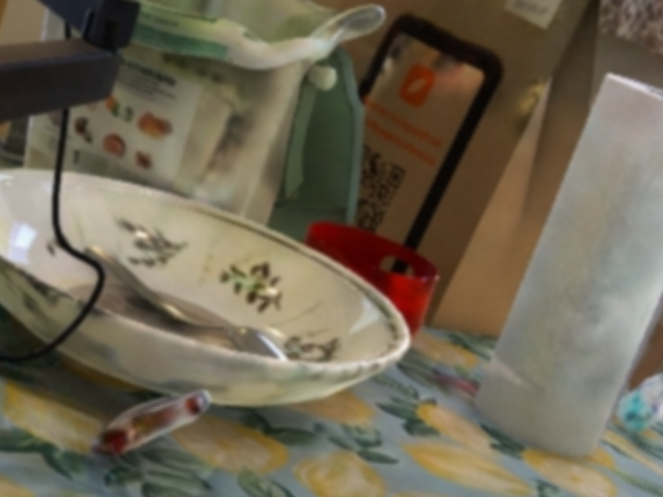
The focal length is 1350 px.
> What's the camera's distance to the point at x=196, y=238? (in inches) Just the number.
43
> Give me the depth of the point at x=630, y=126. (in inches) Just the number.
39
> how far between the point at x=78, y=284 and the point at x=32, y=495
(in inches) Just the number.
12
> Taking depth into account, what's the distance between the point at x=126, y=300 and the point at x=131, y=462? (in inches) Just the number.
10
> Estimate the camera's range to the point at x=78, y=284. (in inches) Just the number.
39
> Which is more close to camera, the point at x=538, y=189 or the point at x=131, y=462?
point at x=131, y=462
> What is the Euclidean distance between the point at x=196, y=238 and the point at x=538, y=189? (in inches) Just the number.
14
